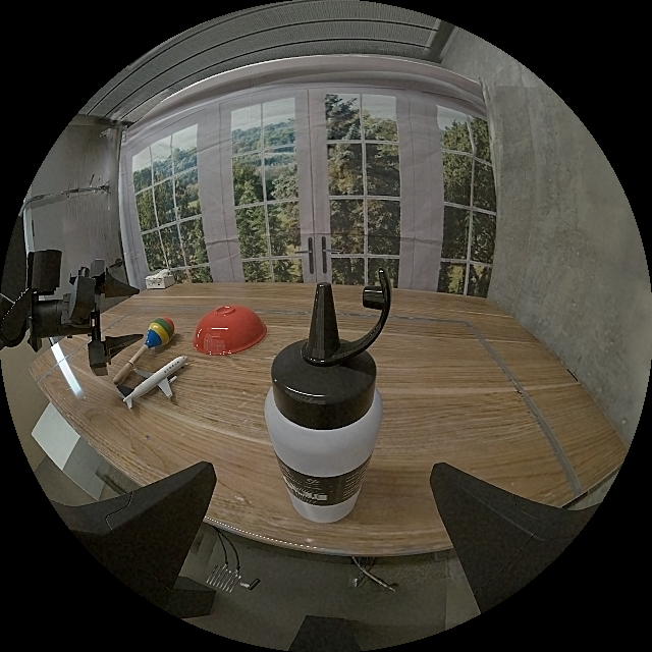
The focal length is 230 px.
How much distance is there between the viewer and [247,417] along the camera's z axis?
260mm

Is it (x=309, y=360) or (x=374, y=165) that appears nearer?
(x=309, y=360)

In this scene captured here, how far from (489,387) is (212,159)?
1032 millimetres

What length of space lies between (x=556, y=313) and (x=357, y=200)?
68.0cm

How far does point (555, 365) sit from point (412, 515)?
490mm

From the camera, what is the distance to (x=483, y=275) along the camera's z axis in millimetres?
706

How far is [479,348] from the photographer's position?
15.75 inches

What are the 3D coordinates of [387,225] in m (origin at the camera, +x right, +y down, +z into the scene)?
(0.203, -0.331, 0.675)

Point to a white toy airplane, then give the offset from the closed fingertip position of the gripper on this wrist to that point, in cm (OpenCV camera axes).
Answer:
(161,378), offset (-26.3, 2.6, 21.9)

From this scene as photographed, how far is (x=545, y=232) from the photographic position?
37.4cm

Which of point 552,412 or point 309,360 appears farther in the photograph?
point 552,412

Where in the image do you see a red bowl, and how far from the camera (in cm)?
(232,323), 39.6 cm

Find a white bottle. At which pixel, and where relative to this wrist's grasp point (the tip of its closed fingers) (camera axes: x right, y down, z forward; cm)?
(315, 487), offset (-0.5, 2.9, 3.1)

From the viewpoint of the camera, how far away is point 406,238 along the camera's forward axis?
0.686 m

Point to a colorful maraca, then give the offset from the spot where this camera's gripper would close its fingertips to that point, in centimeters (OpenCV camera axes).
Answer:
(163, 326), offset (-33.5, -5.7, 31.4)

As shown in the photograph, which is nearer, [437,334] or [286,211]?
[437,334]

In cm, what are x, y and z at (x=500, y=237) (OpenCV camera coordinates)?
(64.8, -32.7, 61.6)

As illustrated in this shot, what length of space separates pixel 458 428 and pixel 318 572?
0.904 m

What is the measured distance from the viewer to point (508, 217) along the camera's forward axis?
1.787 ft

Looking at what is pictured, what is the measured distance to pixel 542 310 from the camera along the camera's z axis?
41.5 centimetres

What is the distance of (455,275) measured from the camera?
72.8cm
